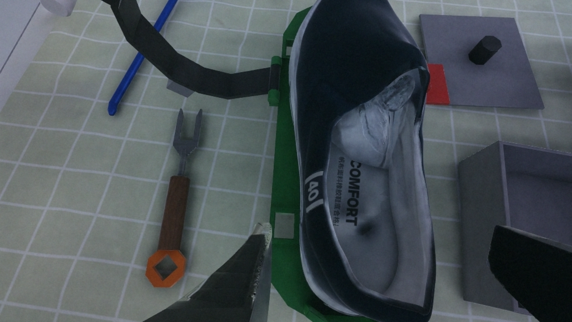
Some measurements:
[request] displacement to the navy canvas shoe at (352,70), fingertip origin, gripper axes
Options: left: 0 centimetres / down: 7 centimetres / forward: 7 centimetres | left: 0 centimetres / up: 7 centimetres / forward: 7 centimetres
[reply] left: 0 centimetres / up: 7 centimetres / forward: 7 centimetres
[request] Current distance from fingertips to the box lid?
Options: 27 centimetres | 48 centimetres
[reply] 27 centimetres
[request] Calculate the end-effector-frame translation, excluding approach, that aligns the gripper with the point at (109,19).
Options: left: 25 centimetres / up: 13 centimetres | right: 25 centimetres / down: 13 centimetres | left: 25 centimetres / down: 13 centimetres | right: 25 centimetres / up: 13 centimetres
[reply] left: 25 centimetres / up: 13 centimetres
